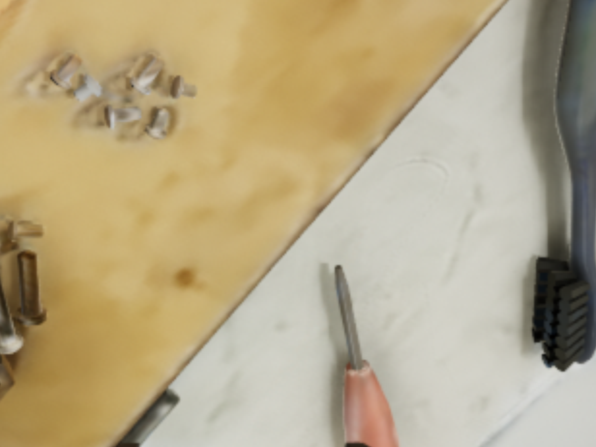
The 3D distance between point (486,213) and point (569,240) comes to 0.02 metres.
The straight-line distance between the small orange screwdriver at (360,422) and point (217,186) is 0.07 metres.
The camera is separated from point (569,240) by 0.31 metres.
Measured from the camera, point (35,80) is 0.26 metres away.
The camera is separated from the small orange screwdriver at (360,422) by 0.32 metres.
